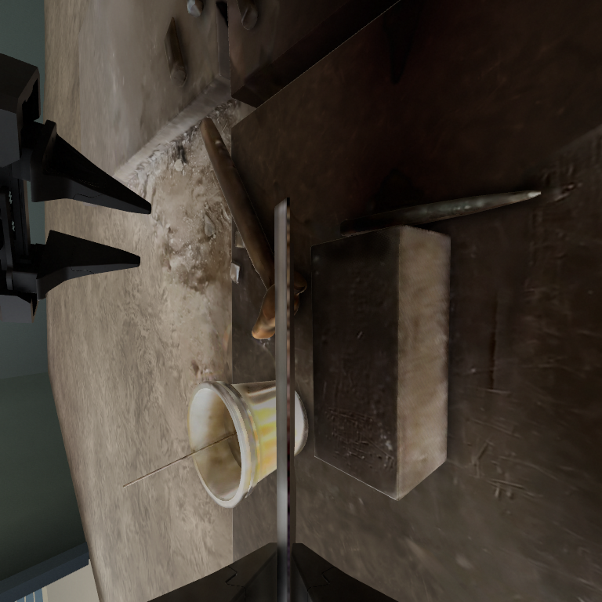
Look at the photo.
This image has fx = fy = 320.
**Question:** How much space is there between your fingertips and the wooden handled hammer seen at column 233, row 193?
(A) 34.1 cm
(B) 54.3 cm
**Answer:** A

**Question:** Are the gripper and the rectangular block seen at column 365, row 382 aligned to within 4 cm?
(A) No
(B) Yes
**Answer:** A

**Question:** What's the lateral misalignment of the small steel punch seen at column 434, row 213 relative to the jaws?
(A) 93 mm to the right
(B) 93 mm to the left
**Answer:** A

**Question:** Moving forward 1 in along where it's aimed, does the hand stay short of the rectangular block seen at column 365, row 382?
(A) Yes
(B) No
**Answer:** A

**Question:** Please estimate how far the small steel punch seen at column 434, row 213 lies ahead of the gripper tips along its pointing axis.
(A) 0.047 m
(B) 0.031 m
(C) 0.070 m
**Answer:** C

